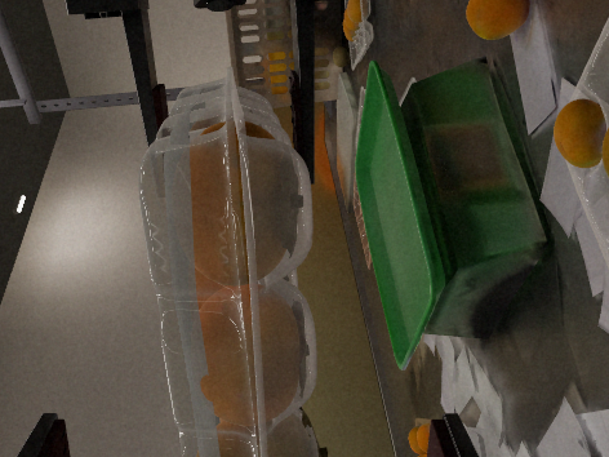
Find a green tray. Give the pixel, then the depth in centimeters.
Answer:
[409, 256], 71.7 centimeters

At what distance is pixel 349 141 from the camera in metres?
1.664

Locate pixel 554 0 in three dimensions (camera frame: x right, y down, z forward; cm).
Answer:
(20.5, -18.7, 56.3)

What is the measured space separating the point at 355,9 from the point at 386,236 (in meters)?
0.640

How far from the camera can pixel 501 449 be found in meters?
0.778

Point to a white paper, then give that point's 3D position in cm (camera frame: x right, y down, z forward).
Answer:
(525, 47), at (20.2, -16.5, 62.3)

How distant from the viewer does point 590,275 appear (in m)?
0.536

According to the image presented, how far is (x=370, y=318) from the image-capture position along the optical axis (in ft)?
5.539

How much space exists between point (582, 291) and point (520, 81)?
0.684 feet

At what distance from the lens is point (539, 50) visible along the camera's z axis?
1.949 ft

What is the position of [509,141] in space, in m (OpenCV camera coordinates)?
(0.197, -0.084, 0.654)

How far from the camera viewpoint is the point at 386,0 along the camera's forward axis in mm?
1193

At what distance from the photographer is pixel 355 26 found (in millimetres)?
1358

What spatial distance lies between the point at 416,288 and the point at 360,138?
0.232 m

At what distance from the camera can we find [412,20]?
3.368 feet

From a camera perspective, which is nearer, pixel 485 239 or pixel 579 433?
pixel 579 433

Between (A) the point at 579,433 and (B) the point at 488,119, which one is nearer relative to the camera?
(A) the point at 579,433

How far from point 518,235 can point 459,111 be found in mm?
151

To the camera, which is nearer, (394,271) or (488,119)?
(488,119)
